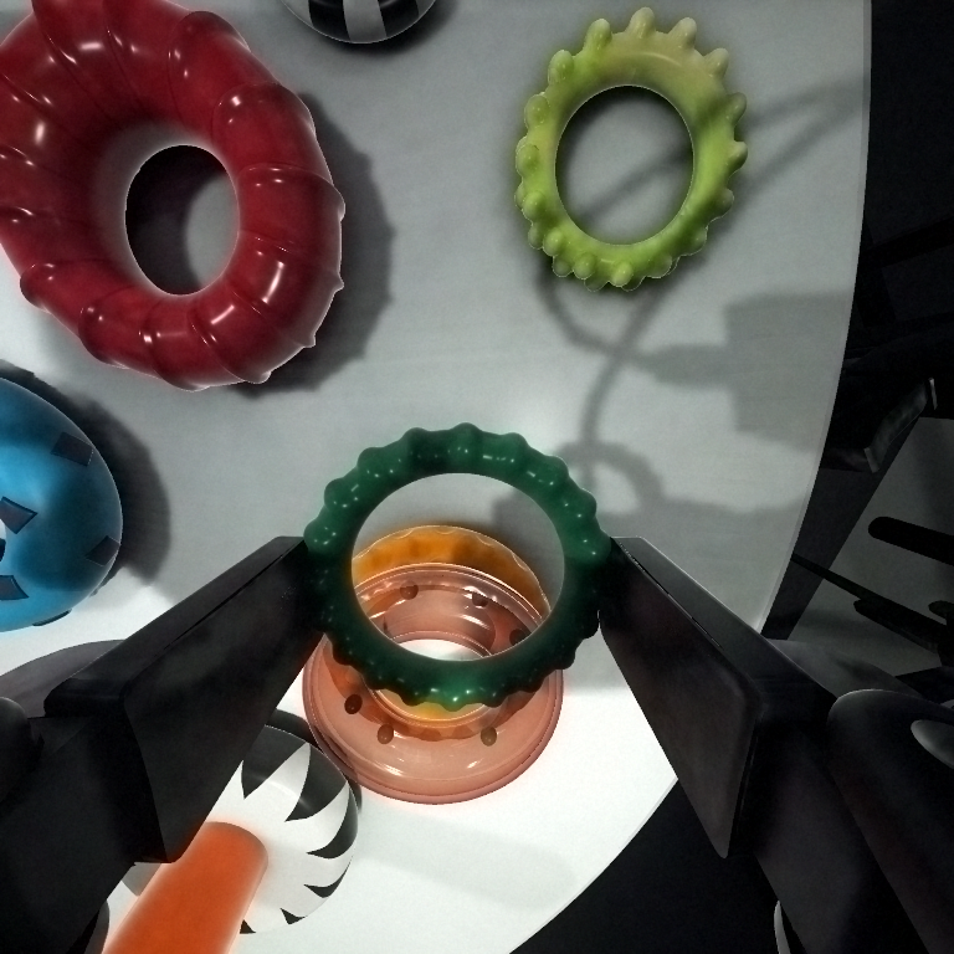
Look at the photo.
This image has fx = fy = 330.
**Question:** Relative to the TCP, is the red ring at (114,71) off to the right?
**Answer:** No

**Question:** How much should the hand move in the plane perpendicular to the gripper's axis to point right at the lime green ring at (716,154), in mm?
**Answer:** 73 right, 105 up

**Question:** How far ahead of your fingertips is the lime green ring at (716,154), counting only the way the gripper faces, in mm? Just the number.
**Answer:** 48

**Question:** Distance the end effector must still advance to come level with the red ring at (114,71), in mm? Just the number.
**Answer:** 34

